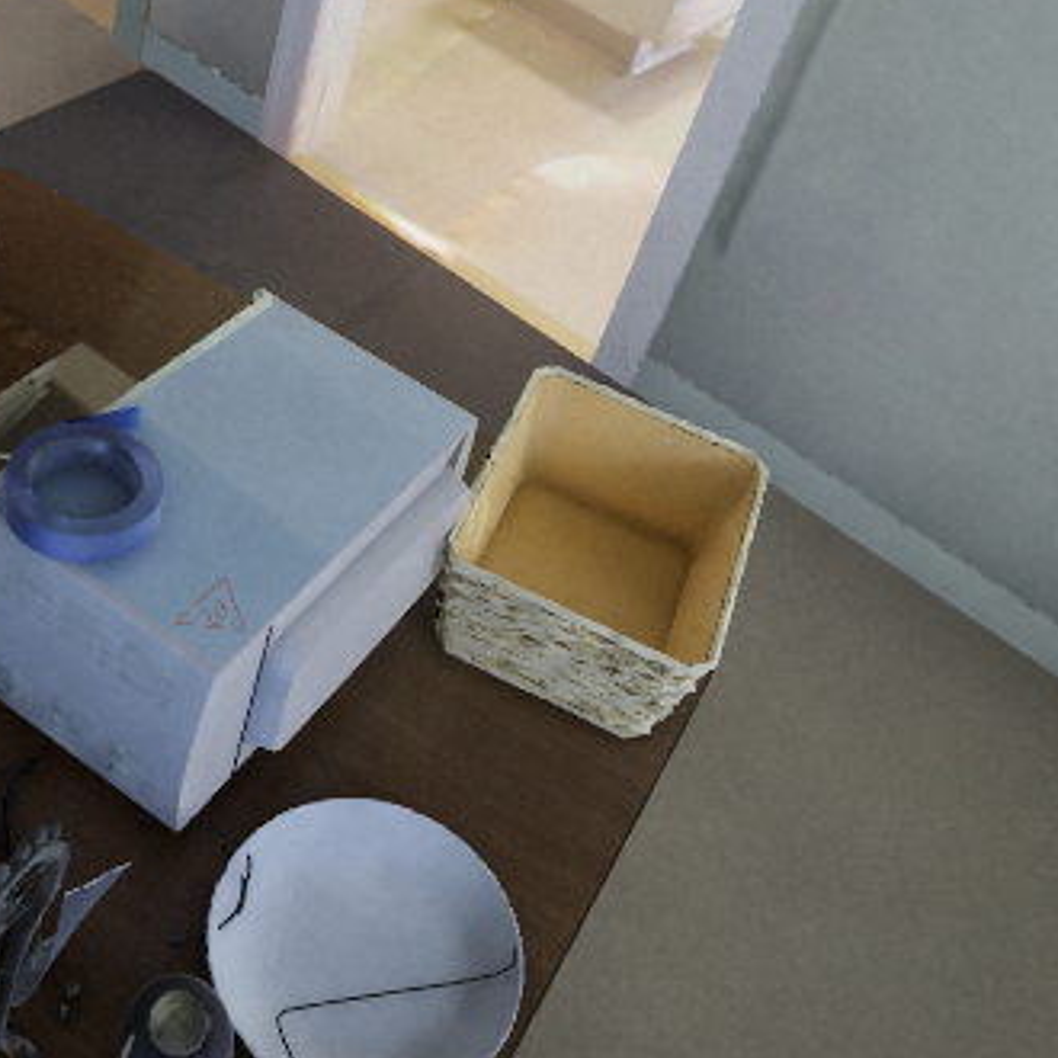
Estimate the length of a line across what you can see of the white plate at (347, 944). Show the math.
Real size ≈ 22.1 cm
Edge pixels: (208, 959), (521, 948)
Size in pixels = √((521 - 208)² + (959 - 948)²) = 313 px
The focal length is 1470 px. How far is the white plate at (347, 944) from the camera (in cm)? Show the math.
Distance = focal length · real size / size in pixels = 1470 · 22.1 / 313 = 103.8 cm
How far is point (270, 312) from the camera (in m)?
1.235
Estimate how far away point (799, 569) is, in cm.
258.7
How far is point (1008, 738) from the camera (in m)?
2.401
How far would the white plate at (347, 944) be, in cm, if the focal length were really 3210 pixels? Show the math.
Distance = focal length · real size / size in pixels = 3210 · 22.1 / 313 = 226.6 cm
